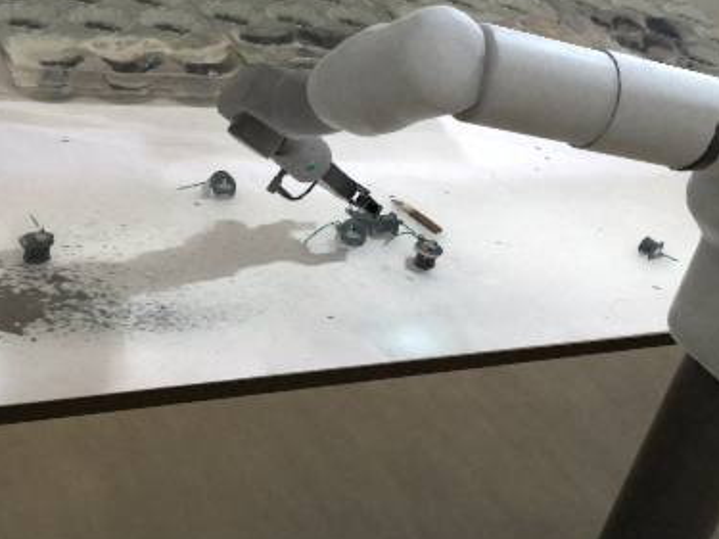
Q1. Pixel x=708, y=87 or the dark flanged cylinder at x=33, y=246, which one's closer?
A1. pixel x=708, y=87

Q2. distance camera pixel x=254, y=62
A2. 5.8 ft

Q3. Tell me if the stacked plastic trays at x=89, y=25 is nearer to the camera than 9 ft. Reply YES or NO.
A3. YES

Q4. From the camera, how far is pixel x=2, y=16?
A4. 5.5 ft

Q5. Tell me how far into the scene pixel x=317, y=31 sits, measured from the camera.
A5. 6.2 ft

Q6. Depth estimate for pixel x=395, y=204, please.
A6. 5.0 ft

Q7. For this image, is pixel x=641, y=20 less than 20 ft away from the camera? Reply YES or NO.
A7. YES

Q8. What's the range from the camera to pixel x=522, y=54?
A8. 2.8 ft

